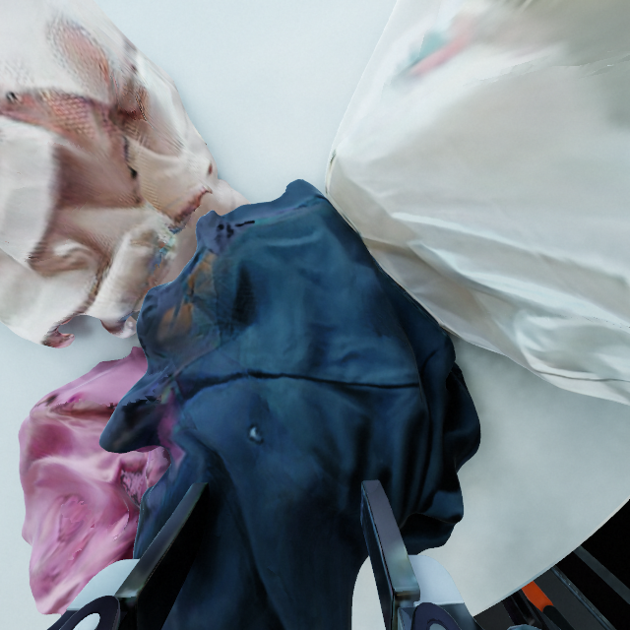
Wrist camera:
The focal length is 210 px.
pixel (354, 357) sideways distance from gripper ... Right by 1.4 in
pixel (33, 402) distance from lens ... 6.5 in
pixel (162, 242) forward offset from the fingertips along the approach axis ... 1.6 in
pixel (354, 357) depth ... 4.3 in
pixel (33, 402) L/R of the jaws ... Left
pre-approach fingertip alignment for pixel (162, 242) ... Left by 3.3 in and up by 5.1 in
